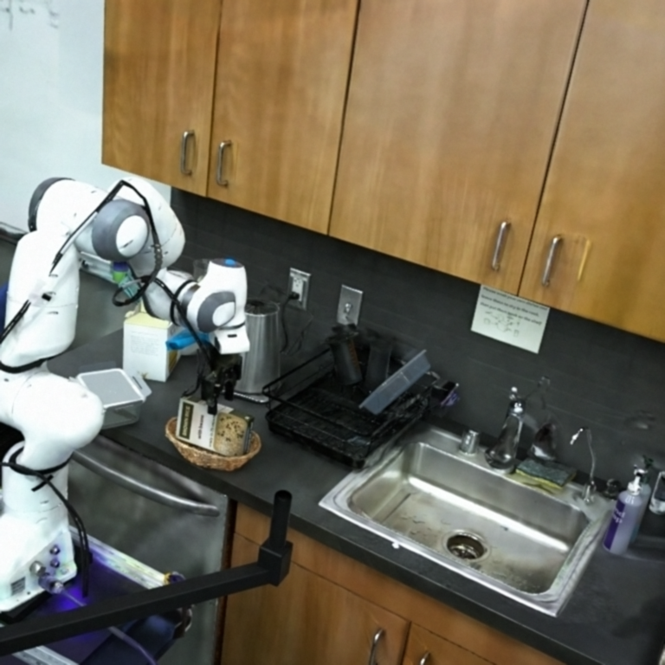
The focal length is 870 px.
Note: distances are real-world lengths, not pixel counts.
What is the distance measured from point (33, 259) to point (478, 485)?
49.06 inches

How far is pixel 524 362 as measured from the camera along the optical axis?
2.16 meters

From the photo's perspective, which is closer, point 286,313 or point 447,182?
point 447,182

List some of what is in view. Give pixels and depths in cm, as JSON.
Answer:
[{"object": "bluish clear container", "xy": [388, 386], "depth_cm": 211.1}, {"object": "black dish rack", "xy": [447, 389], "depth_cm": 219.0}, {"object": "cabinet door", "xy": [141, 106], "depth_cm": 213.6}]

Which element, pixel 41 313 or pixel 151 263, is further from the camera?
pixel 151 263

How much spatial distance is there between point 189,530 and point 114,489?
0.23 meters

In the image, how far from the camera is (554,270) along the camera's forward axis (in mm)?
1741

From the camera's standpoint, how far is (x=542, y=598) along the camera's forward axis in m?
1.73

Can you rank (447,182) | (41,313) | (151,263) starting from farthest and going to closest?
(447,182) > (151,263) > (41,313)

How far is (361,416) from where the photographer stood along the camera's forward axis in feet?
7.38

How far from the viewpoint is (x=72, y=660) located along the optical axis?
1.45 meters

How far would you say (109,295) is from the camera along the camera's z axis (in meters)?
3.08

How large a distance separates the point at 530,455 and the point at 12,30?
7.048 feet

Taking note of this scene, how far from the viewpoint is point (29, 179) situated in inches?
120.90

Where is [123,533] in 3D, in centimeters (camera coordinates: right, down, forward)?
(-52.3, 50.3, 218.6)

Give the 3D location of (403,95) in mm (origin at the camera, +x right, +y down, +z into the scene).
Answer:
(146, -484, 1788)

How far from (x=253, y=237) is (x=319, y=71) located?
693 mm

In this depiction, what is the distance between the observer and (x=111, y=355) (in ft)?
7.86
